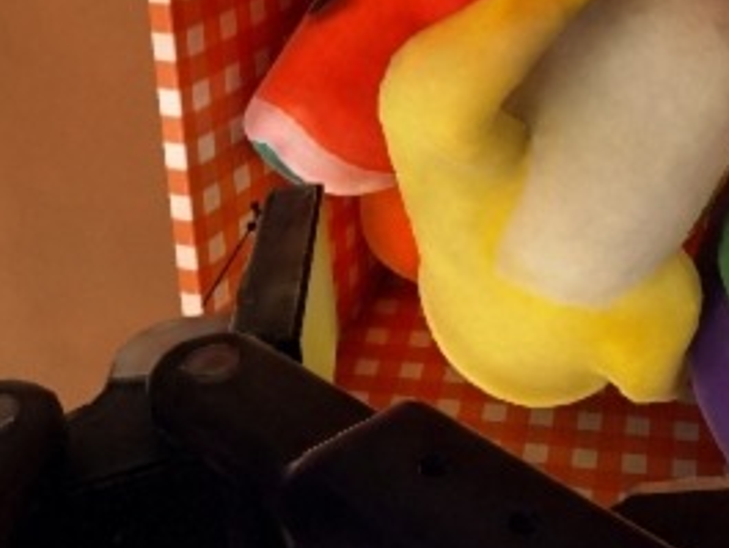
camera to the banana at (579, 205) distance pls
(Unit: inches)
8in
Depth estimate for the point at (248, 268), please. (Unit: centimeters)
14cm
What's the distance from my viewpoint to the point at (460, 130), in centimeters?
19cm
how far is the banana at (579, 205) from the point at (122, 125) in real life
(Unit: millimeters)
148mm
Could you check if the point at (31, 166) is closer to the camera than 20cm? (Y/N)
N
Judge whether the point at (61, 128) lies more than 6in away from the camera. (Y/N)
Y
